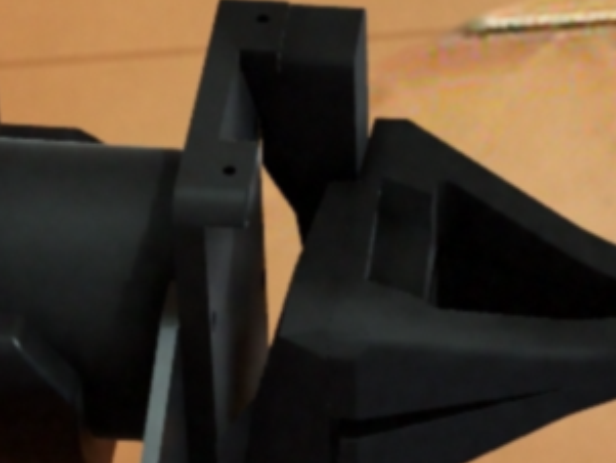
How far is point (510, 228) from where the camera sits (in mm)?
694

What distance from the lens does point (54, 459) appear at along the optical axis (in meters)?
0.685

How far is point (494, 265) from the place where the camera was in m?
0.704

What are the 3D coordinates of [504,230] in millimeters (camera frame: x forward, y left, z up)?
(695, -38, 0)

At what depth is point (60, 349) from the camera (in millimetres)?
674

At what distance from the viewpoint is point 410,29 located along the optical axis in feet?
5.947

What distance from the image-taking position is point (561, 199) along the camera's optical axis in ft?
5.792

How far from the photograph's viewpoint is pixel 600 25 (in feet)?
5.921

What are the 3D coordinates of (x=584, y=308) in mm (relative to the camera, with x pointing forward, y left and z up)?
(697, -54, -15)

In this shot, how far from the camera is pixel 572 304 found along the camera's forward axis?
2.291 feet

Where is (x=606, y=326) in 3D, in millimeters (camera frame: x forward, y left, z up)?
(677, -56, -18)

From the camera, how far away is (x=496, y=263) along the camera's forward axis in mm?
704
